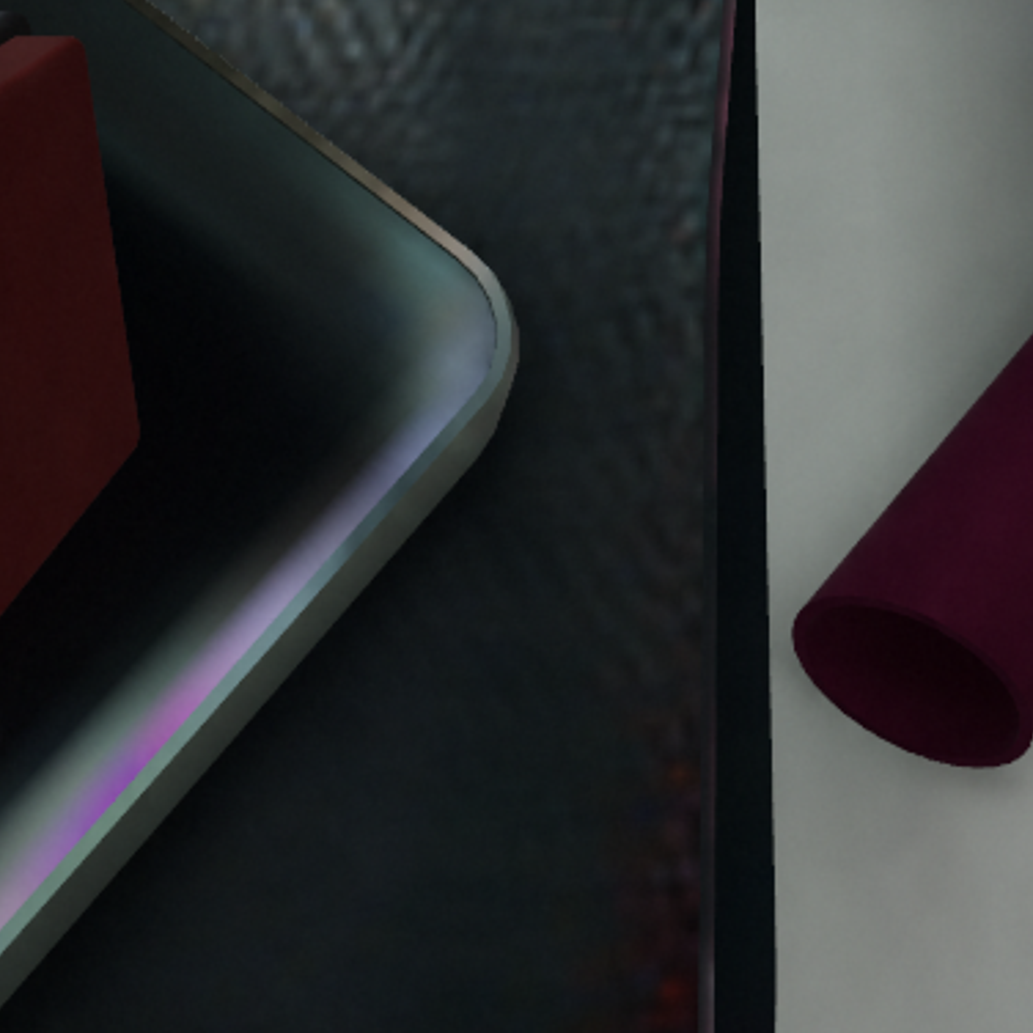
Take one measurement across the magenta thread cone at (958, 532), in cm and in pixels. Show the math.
Real size ≈ 8.2 cm
Endpoints: (893, 743), (1015, 354)
Size in pixels = √((1015 - 893)² + (743 - 354)²) = 408 px
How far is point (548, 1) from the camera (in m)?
0.203
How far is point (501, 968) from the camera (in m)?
0.173
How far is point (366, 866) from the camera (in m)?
0.173
